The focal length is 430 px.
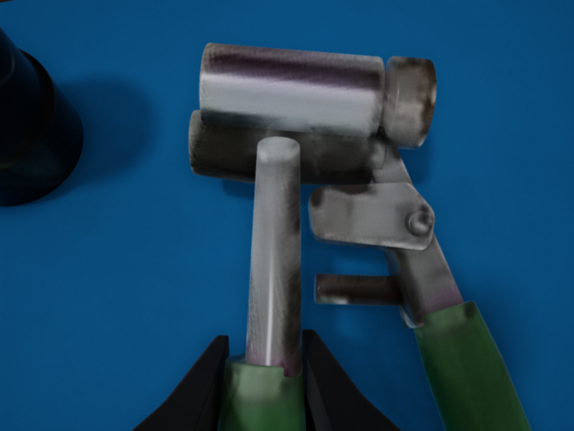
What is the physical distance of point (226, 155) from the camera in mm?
114

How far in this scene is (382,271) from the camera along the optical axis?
140mm

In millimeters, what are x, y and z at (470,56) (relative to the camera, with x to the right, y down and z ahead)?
(71, -61, 167)

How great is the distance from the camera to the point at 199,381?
8.4cm

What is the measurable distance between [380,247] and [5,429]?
0.376 ft

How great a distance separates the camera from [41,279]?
13.3 centimetres

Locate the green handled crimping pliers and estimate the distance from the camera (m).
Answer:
[249, 133], 0.112 m

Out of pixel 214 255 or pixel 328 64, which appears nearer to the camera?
pixel 328 64

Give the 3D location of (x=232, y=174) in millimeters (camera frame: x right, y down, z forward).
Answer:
(-15, -11, 118)

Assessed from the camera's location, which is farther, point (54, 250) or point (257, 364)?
point (54, 250)

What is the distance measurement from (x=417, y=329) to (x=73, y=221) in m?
0.109

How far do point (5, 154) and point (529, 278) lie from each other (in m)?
0.163

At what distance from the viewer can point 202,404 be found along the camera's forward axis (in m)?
0.075

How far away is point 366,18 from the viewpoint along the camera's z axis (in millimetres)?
169

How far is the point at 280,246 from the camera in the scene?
9.1cm

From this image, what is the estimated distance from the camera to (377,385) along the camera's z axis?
130 mm

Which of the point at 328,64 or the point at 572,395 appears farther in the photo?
the point at 572,395

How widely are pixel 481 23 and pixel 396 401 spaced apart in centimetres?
14.5
